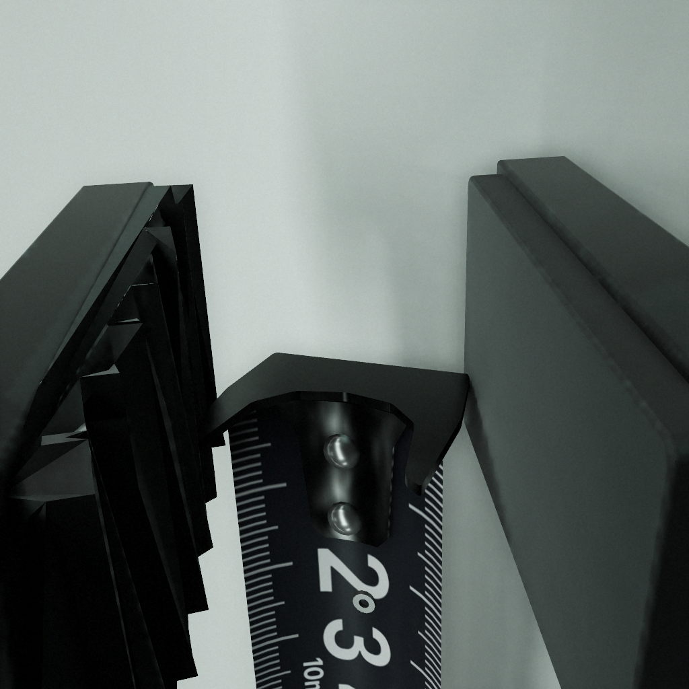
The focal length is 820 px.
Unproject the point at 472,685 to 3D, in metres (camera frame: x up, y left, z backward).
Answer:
(-0.049, -0.019, -0.119)

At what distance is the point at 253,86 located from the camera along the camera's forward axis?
0.327ft

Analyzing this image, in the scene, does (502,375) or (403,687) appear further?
(403,687)

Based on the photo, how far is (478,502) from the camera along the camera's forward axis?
10.8cm

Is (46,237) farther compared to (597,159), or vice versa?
(597,159)

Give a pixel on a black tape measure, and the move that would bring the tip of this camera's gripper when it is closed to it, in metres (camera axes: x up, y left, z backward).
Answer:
[349, 441], offset (-0.013, -0.001, 0.000)

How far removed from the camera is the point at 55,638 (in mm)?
37

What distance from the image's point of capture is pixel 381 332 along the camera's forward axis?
105 mm

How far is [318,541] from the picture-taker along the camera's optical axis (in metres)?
0.089

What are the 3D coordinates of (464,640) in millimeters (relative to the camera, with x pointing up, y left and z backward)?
(-42, -17, -117)

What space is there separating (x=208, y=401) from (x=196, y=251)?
0.59 inches

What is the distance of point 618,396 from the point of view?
4.2 cm

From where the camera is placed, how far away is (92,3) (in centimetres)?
10.3

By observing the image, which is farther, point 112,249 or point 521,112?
point 521,112

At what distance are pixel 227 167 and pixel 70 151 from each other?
24 millimetres

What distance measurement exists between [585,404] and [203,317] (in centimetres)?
4.3

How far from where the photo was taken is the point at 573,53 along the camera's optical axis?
86mm
